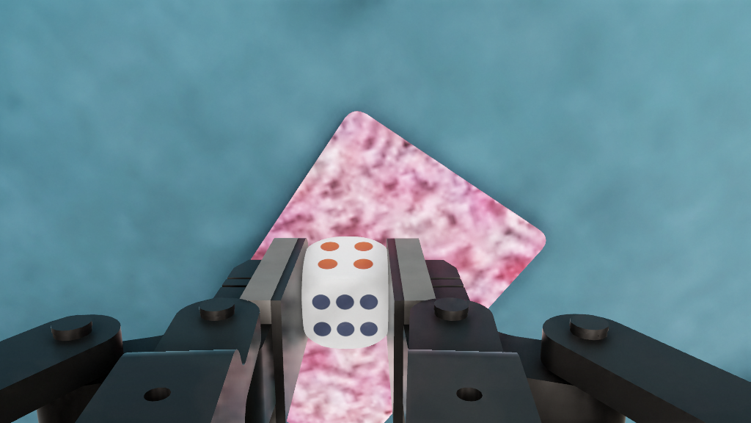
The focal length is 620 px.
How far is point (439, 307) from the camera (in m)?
0.088
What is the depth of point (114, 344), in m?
0.083
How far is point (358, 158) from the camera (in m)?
0.139
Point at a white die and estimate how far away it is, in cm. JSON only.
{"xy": [340, 265], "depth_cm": 12.4}
